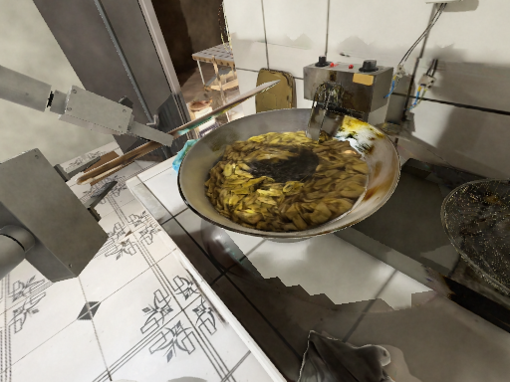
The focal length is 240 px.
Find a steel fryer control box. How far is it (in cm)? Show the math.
Pixel: (355, 90)
Edges: (304, 97), (388, 97)
Apparent span = 388 - 304 = 84 px
Physical span ≈ 26.5 cm
Depth = focal length * physical span / apparent span = 240 * 26.5 / 84 = 75.7 cm
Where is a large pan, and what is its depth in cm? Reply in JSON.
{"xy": [202, 152], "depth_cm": 78.9}
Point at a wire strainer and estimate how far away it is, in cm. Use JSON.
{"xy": [504, 179], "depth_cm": 59.3}
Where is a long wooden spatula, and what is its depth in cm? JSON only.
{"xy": [209, 117], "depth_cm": 57.8}
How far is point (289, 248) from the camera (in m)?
0.698
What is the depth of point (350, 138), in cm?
77.0
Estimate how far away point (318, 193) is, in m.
0.608
